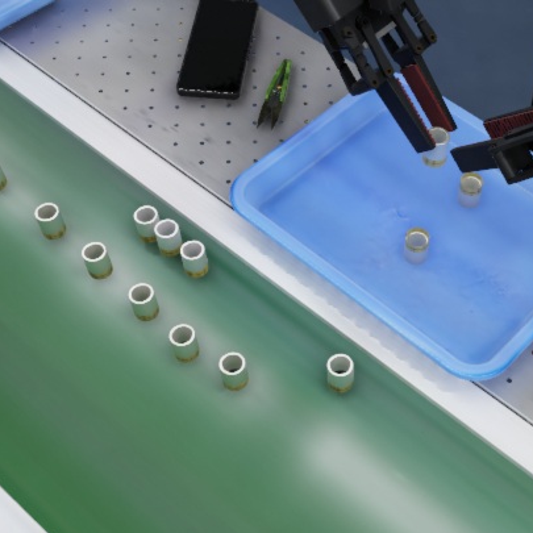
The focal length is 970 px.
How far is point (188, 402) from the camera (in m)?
0.867
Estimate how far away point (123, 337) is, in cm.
90.4
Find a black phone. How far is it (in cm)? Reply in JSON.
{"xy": [223, 75], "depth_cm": 108.7}
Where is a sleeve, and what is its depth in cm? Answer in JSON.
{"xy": [415, 252], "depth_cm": 93.3}
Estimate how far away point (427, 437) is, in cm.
85.1
